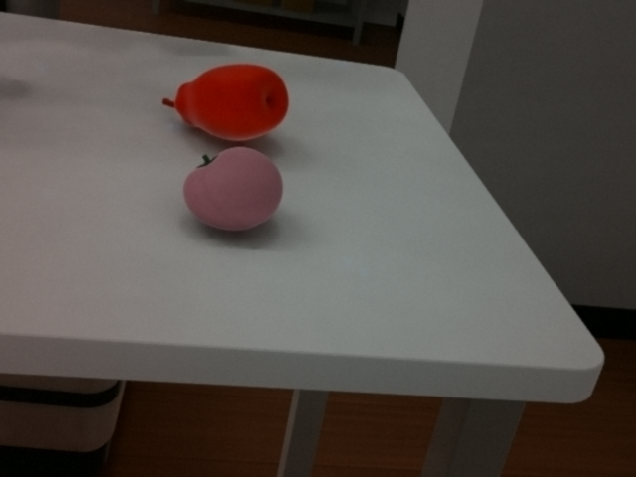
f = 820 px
Would you say the spot at (300, 397) or the pink tomato @ (230, 187) is farther from the camera? Tell me briefly. -> It's the spot at (300, 397).
Would you say the red pear shaped fruit @ (230, 87) or the spot at (94, 65) is farther from the camera? Tell me briefly. -> It's the spot at (94, 65).
Would you say the spot at (147, 116) or the spot at (556, 416) is farther from the camera? Tell me briefly. -> It's the spot at (556, 416).
